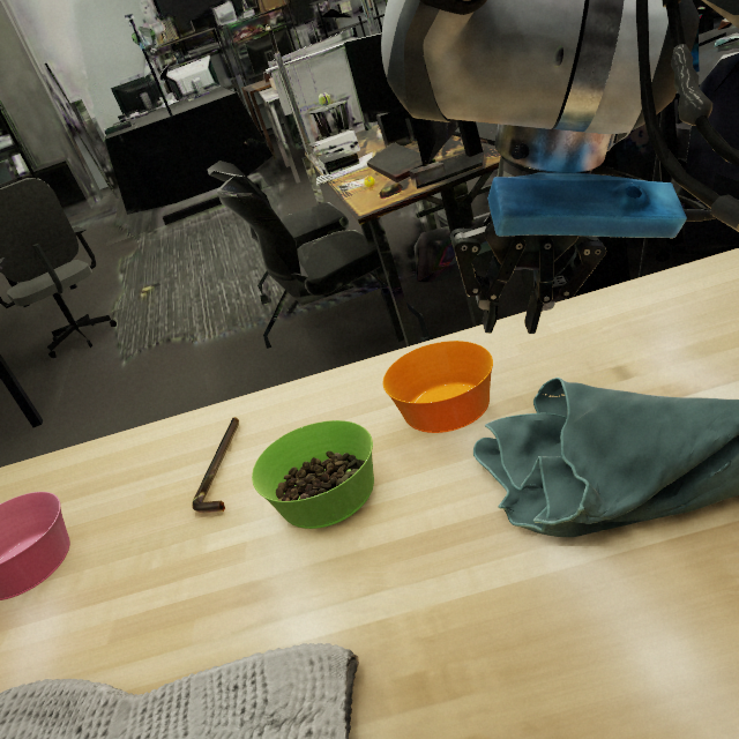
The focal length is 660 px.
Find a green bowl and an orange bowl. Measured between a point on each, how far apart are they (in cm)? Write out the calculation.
Green bowl: at (331, 438), depth ~ 68.2 cm
Orange bowl: at (443, 402), depth ~ 65.4 cm
Gap in the image plane ~ 11.8 cm
Depth gap = 68.2 - 65.4 = 2.8 cm
Straight-line distance = sqrt(gap in the image plane**2 + depth gap**2) = sqrt(11.8**2 + 2.8**2) = 12.1 cm
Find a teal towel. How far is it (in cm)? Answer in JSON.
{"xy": [564, 473], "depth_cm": 55.8}
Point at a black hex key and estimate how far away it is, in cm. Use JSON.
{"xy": [198, 502], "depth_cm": 68.6}
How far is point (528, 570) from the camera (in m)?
0.511
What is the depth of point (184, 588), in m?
0.601
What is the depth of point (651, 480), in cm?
50.9
